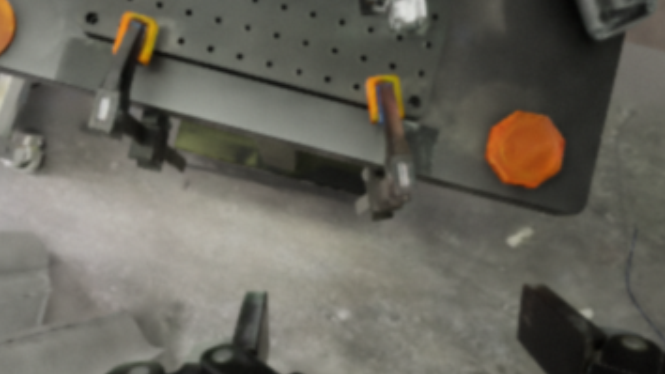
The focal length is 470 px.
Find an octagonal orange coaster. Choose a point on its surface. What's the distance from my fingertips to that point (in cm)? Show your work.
Where the fingertips would meet: pixel (388, 299), depth ≈ 17.2 cm
Octagonal orange coaster: pixel (525, 149), depth ≈ 40.2 cm
Ahead = object depth - fingertip depth = 40.2 - 17.2 = 23.0 cm
Right of the fingertips ≈ 15.6 cm
Down from the fingertips ≈ -9.4 cm
Straight-line distance = √(ahead² + right² + down²) = √(23.0² + 15.6² + (-9.4)²) = 29.3 cm
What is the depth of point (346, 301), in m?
1.25
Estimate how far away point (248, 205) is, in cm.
125.2
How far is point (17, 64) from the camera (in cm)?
39.8
